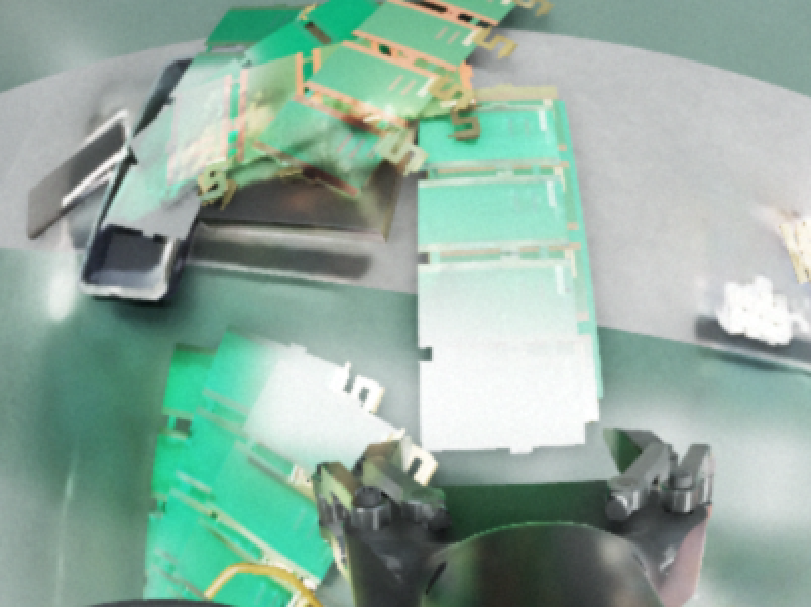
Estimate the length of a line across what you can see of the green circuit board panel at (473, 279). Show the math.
Physical size ≈ 8.0 cm
Edge pixels: (417, 283), (572, 274)
Size in the image = √((572 − 417)² + (283 − 274)²) = 155 px
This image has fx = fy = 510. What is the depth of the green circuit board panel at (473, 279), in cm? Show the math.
Distance = focal length × physical size / size in the image = 510 × 8.0 / 155 = 26.3 cm
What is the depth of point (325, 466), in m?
0.144
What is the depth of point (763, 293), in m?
0.263
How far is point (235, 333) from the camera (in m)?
0.266
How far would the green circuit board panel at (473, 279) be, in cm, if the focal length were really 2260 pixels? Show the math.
Distance = focal length × physical size / size in the image = 2260 × 8.0 / 155 = 116.6 cm
